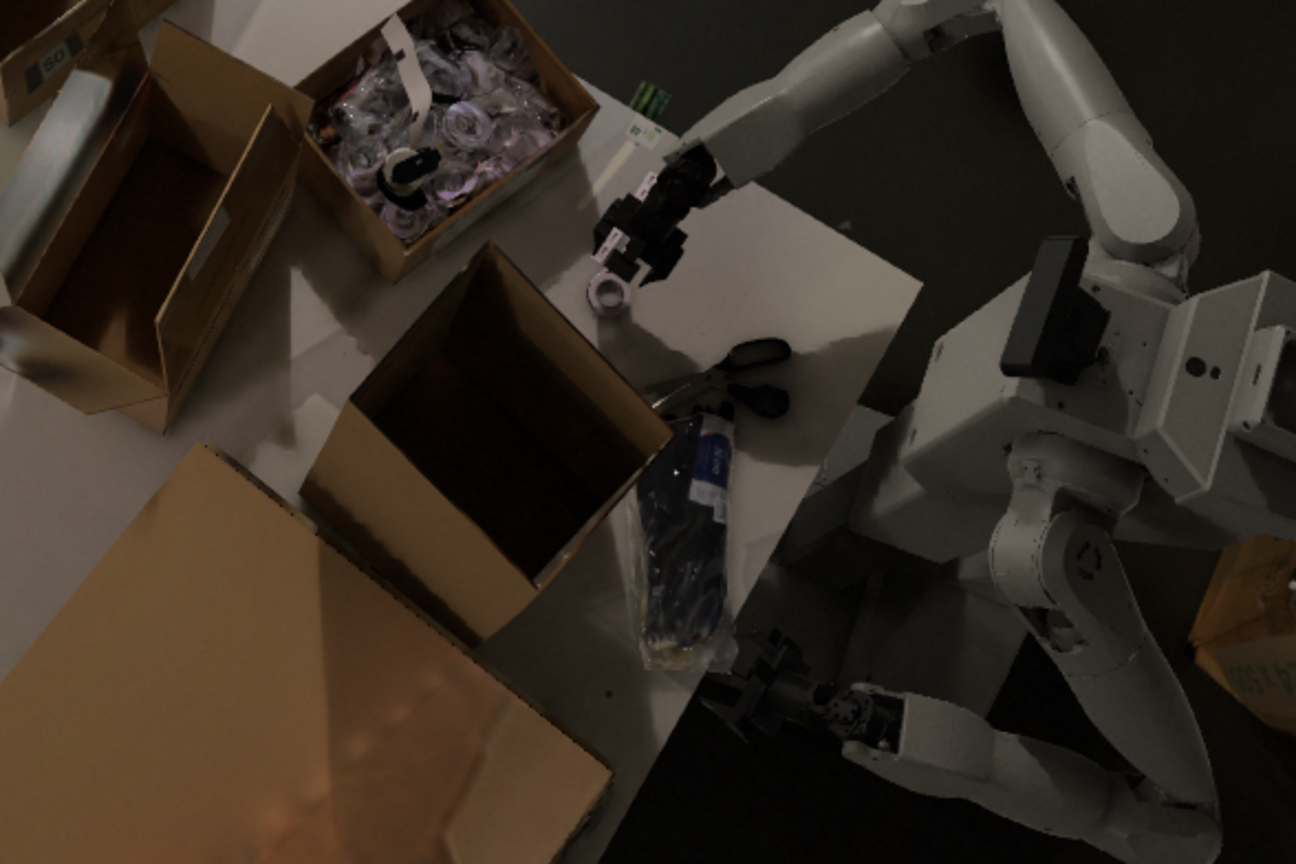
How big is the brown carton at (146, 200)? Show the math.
True size ≈ 49.7 cm
Edges: (39, 387), (231, 55)
Apparent size = √((231 − 39)² + (387 − 55)²) = 384 px
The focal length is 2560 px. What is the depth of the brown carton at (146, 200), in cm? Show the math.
Depth = focal length × true size ÷ apparent size = 2560 × 49.7 ÷ 384 = 331.3 cm
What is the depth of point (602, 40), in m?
4.746
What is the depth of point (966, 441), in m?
3.139
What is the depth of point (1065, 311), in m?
2.871
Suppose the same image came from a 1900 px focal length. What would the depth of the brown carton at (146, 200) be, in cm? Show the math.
Depth = focal length × true size ÷ apparent size = 1900 × 49.7 ÷ 384 = 245.9 cm
